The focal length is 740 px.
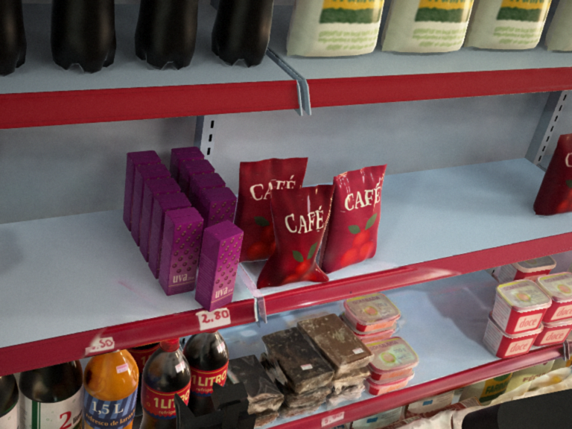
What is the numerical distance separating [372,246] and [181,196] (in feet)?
1.193

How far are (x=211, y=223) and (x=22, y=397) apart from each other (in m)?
0.392

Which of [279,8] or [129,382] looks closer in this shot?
[129,382]

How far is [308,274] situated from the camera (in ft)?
4.007

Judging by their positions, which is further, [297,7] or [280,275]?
[280,275]

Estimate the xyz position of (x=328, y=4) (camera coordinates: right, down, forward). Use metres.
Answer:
(0.058, -0.289, 1.015)

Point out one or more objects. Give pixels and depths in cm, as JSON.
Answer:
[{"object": "tall tub", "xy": [513, 302], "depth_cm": 160.9}, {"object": "flat tub", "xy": [378, 315], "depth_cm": 156.7}, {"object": "purple drink pack", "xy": [178, 253], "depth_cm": 111.5}, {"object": "coffee bag", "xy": [289, 216], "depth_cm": 116.6}]

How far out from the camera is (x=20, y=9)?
83.0cm

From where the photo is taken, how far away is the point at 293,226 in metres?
1.170

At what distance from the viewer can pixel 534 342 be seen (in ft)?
5.735

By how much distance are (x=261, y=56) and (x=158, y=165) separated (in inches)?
12.29

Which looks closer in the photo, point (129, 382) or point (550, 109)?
point (129, 382)

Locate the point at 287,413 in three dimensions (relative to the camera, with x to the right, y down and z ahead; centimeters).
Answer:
(0.2, 37.8, 140.6)

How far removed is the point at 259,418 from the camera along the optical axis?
1.379 metres

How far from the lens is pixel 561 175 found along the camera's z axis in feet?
5.007

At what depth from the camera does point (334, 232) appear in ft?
4.074

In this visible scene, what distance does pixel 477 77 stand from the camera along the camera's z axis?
114.4 cm

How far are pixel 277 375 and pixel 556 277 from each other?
2.395 ft
